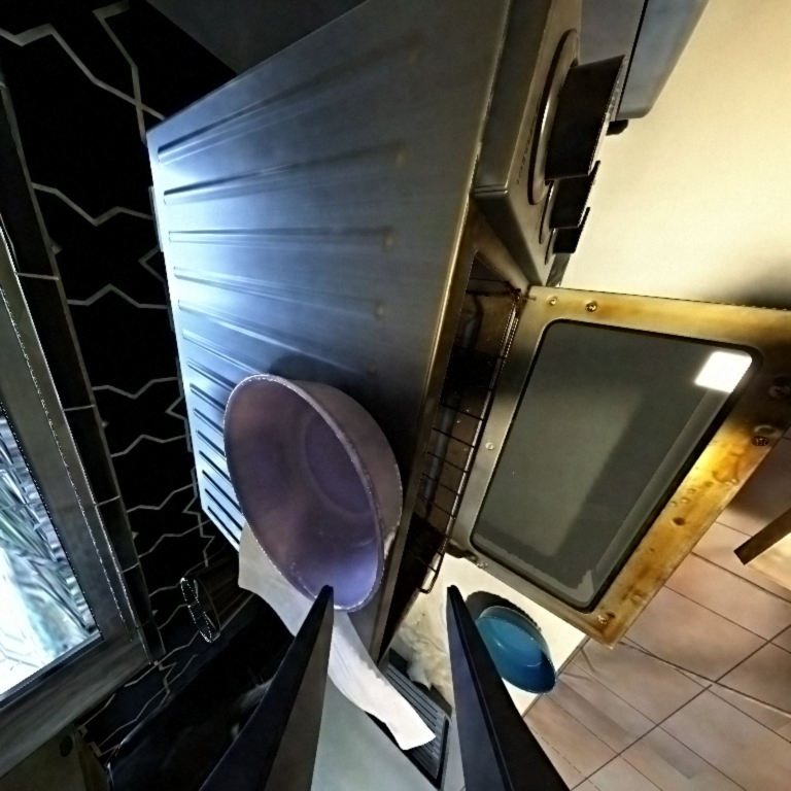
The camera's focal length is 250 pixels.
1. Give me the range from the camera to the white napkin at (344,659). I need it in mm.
185 mm.
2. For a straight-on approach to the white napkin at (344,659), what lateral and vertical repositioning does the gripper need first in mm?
37 mm left / 147 mm down.
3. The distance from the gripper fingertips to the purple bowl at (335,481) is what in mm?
87 mm.
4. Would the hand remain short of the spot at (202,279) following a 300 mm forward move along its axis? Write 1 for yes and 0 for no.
0
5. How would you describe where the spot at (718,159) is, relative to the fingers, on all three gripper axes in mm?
269 mm right / 243 mm up / 155 mm forward.
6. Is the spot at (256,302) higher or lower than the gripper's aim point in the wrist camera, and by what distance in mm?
116 mm up.
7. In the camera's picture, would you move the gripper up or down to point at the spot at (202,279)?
Up.
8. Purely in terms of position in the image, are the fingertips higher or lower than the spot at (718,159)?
Lower.
